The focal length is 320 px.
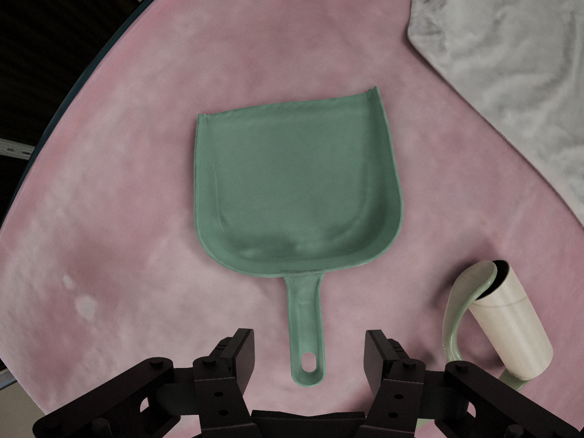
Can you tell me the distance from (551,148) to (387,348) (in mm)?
243

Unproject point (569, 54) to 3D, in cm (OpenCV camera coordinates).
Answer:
(28.6, -17.0, 20.3)

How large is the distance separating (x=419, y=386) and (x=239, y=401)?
0.160 feet

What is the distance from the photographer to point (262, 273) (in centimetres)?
19.7

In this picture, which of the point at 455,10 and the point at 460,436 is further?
the point at 455,10

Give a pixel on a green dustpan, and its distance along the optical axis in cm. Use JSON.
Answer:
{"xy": [279, 205], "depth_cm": 22.7}

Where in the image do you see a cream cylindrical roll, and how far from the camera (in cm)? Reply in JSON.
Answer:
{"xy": [531, 344], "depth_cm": 17.6}

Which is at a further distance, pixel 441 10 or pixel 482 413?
pixel 441 10

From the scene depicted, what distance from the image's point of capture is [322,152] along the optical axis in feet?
0.737

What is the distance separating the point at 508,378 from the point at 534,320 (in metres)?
0.061

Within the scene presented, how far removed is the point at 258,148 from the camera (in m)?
0.227

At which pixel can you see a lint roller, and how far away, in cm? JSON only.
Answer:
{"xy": [471, 281], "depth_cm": 19.7}

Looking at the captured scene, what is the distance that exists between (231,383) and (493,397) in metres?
0.077

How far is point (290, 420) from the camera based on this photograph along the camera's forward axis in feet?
0.231

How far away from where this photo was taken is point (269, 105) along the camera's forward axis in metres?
0.226

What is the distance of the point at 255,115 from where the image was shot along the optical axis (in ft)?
0.744

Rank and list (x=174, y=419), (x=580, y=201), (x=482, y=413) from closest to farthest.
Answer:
(x=482, y=413)
(x=174, y=419)
(x=580, y=201)

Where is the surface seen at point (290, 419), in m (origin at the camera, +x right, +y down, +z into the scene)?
(0.000, 0.052, 0.071)

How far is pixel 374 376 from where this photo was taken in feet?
0.381

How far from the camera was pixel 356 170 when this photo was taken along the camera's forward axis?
0.223 m
